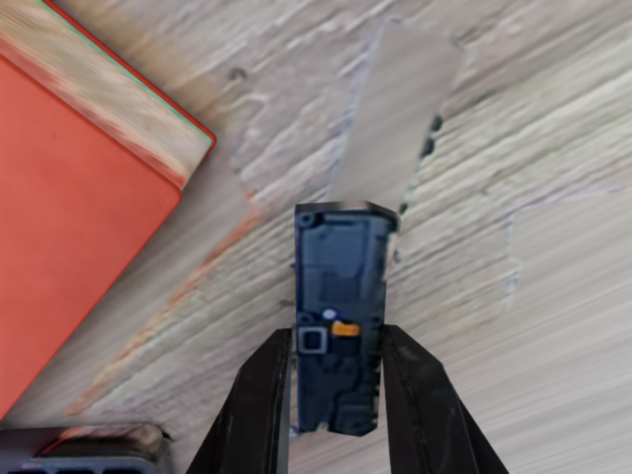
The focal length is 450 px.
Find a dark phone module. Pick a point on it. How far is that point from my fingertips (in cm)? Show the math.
Where the fingertips would meet: at (336, 333), depth ≈ 10.6 cm
Dark phone module: at (340, 394), depth ≈ 11.1 cm
Forward = object depth - fingertip depth = 11.1 - 10.6 = 0.5 cm
Right of the fingertips ≈ 0.1 cm
Down from the fingertips ≈ 1.6 cm
Total distance = sqrt(forward^2 + right^2 + down^2) = sqrt(0.5^2 + 0.1^2 + 1.6^2) = 1.7 cm
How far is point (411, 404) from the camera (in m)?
0.075
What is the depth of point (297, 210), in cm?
8.7
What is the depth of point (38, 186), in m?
0.088
